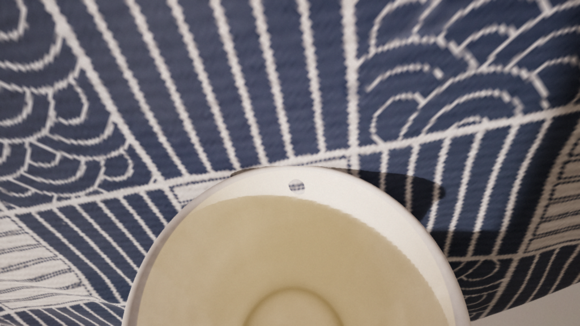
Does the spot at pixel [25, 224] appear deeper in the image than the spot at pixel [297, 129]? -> yep
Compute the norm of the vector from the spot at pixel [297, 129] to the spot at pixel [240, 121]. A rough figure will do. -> 2 centimetres
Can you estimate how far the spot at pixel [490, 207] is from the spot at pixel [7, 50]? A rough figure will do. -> 18 centimetres
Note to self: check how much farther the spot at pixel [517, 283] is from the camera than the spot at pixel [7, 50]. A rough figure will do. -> 6 centimetres
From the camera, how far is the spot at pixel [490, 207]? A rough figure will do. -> 10 centimetres
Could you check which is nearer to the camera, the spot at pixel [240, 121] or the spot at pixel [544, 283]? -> the spot at pixel [240, 121]
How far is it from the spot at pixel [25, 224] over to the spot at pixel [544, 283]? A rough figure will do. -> 27 centimetres
